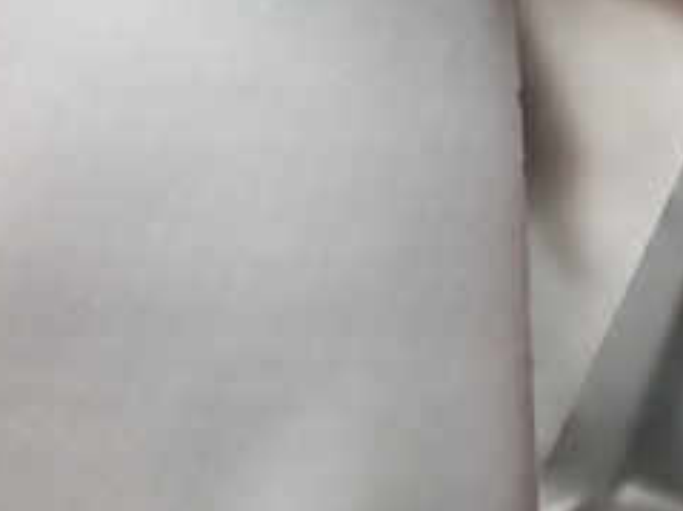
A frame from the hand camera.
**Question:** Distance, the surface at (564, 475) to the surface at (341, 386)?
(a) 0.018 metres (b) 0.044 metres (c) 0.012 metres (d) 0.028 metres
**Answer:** b

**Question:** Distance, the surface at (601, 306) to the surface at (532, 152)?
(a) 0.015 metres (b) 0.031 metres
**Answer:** a

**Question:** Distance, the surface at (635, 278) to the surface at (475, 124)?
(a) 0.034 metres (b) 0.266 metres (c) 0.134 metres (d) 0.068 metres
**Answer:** a

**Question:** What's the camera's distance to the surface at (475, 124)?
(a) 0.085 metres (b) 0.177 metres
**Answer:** a

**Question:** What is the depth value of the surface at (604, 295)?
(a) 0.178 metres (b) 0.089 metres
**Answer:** b

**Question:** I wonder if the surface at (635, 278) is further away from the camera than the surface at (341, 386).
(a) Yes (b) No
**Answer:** a

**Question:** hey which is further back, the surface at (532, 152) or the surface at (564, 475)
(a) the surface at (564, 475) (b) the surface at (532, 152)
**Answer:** a

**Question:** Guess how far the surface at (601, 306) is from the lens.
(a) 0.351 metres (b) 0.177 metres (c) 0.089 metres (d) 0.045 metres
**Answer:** c

